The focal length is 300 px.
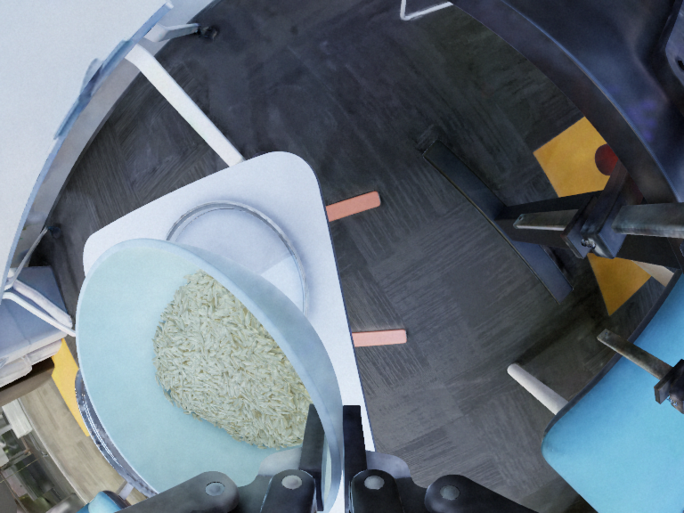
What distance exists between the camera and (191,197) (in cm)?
27.0

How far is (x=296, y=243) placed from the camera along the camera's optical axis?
254mm

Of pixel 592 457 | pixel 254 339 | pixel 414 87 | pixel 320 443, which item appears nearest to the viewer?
pixel 320 443

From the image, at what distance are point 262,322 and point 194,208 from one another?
0.215 meters

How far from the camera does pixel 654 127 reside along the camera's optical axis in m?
0.076

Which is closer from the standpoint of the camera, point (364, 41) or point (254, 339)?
point (254, 339)

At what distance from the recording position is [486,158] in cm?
77.3

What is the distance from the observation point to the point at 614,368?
0.412m

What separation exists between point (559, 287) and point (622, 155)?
2.542ft

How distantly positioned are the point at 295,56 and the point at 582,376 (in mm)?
1456

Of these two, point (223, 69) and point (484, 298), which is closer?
point (484, 298)

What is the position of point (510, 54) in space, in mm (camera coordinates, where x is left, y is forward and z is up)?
(-532, 710, 636)

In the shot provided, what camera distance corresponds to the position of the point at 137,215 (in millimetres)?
287

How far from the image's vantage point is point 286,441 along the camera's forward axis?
0.145 metres

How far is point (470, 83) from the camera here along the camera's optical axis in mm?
753

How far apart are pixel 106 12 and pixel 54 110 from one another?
0.288 m

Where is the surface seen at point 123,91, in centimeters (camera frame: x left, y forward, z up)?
(101.2, 100.9, 76.4)
